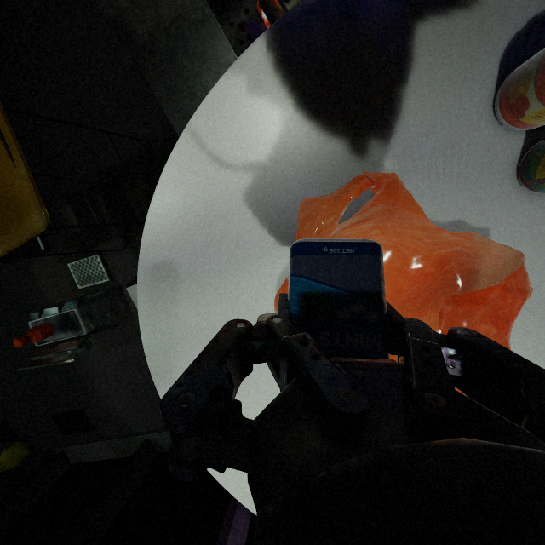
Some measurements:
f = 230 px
Estimate the camera's range to the yellow seat seen at <19, 220>. I need it in inches. Tell me briefly.
=> Maybe 29.2 inches.
Depth order question: does the point at <266, 369> come after the lattice plate seen at <92, 270> going away from the camera? Answer yes or no.
=> no
Let me know how far beyond the point at <537, 396> the point at <476, 54> sits along the viewing direction. I need it in inches. Answer in a sentence.
=> I'd say 5.4 inches.
Could you tell me how far apart the lattice plate seen at <92, 270> and the yellow seat seen at <19, 220> really are? I need it in inches. Answer in a sentence.
=> I'd say 38.4 inches.
camera to the point at <335, 267> distance pls
I need it in inches. Answer in a sentence.
=> The depth is 5.4 inches.
